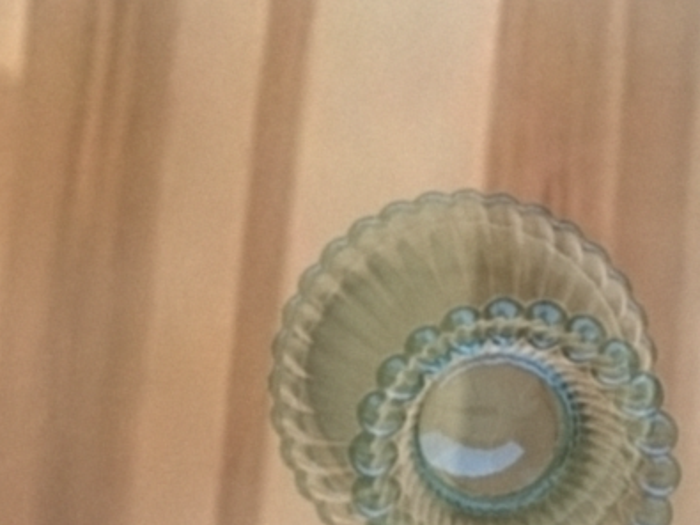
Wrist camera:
Check: the spot at (169, 469) nearer than 51 centimetres to camera? Write 1 for yes and 0 for no.
=> 1
what is distance between the spot at (50, 433) and the spot at (169, 469)
=> 2.3 centimetres
Give the 3D distance separating the spot at (424, 59) and the spot at (241, 41).
=> 3.4 centimetres
Is the spot at (206, 256) less than 60 centimetres out from the lens? Write 1 for yes and 0 for no.
=> 1
